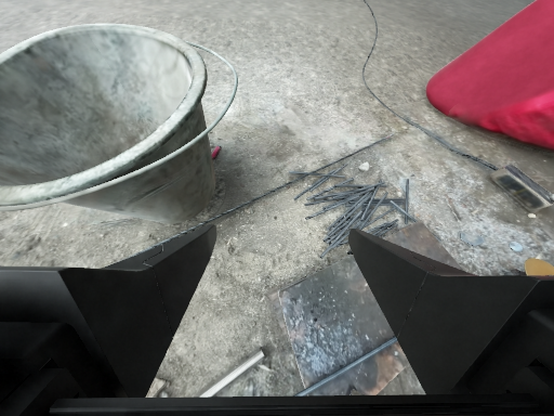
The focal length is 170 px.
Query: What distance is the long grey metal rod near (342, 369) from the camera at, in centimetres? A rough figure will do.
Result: 23 centimetres
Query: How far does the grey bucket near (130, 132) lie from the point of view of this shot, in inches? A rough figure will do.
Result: 15 inches
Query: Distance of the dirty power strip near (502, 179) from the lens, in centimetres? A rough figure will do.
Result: 46 centimetres
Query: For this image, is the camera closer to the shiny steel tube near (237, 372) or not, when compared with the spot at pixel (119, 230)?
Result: yes
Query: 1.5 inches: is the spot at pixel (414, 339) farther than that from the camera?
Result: yes
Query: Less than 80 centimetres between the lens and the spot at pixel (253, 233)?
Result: yes
